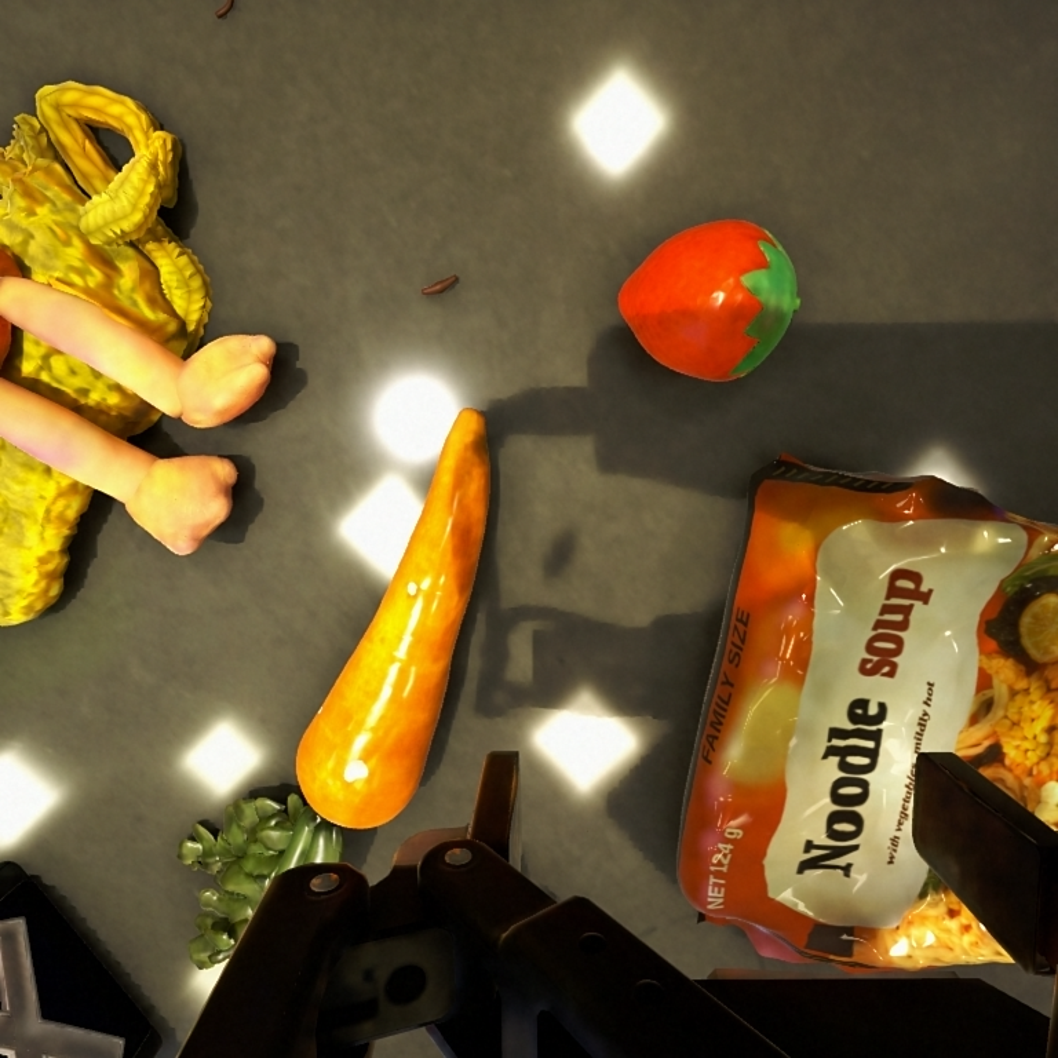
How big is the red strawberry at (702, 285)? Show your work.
True size ≈ 4.4 cm
Edge pixels: (661, 244), (770, 353)
Size in pixels = sqrt((770 - 661)^2 + (353 - 244)^2) = 154 px
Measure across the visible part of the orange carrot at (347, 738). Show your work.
True size ≈ 17.6 cm
Edge pixels: (198, 969), (484, 529)
Size in pixels = sqrt((484 - 198)^2 + (969 - 529)^2) = 525 px
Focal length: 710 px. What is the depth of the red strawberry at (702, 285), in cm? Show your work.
Depth = focal length * true size / size in pixels = 710 * 4.4 / 154 = 20.3 cm
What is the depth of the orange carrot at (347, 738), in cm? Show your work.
Depth = focal length * true size / size in pixels = 710 * 17.6 / 525 = 23.8 cm
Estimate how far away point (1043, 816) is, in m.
0.219
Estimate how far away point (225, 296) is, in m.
0.235
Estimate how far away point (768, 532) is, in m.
0.211
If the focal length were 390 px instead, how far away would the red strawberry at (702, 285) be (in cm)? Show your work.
Depth = focal length * true size / size in pixels = 390 * 4.4 / 154 = 11.1 cm
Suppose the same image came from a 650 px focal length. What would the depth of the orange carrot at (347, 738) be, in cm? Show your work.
Depth = focal length * true size / size in pixels = 650 * 17.6 / 525 = 21.8 cm
